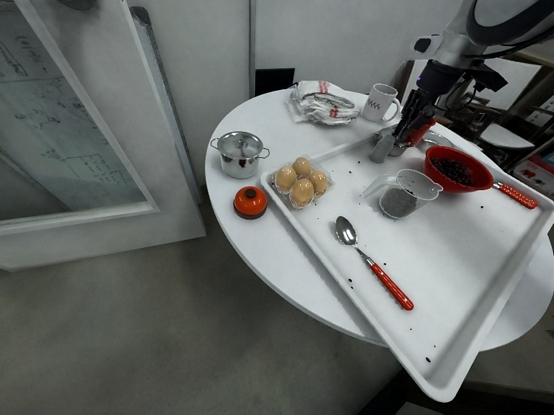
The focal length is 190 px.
Operator: Camera distance of the orange dome at (x=251, y=205)? Tell me briefly.
Robot: It's about 14.6 inches away.
Operator: Could you estimate how far the clear container at (x=402, y=192) is from the camera? Tell me briefly.
Robot: 14.8 inches from the camera.
Operator: How much is the distance from the red handled spoon at (x=342, y=225) to the red bowl at (x=477, y=173)? Tell me briefly.
Robot: Around 17.1 inches, point to point.
Operator: What is the depth value of the white mug at (x=374, y=110)? Tell me briefly.
Robot: Maybe 26.1 inches.
Operator: Quick one: depth of the folded white towels at (x=327, y=115)? Tell me briefly.
Robot: I'd say 23.9 inches.
Operator: Give the range difference of the towel at (x=323, y=90) relative to the red handled spoon at (x=342, y=225). Tell me briefly.
Robot: I'd say 8.4 inches.
Operator: Which has more distance from the camera: the spot at (x=177, y=41) or the red bowl at (x=477, y=173)? Tell me briefly.
Robot: The spot at (x=177, y=41) is deeper.
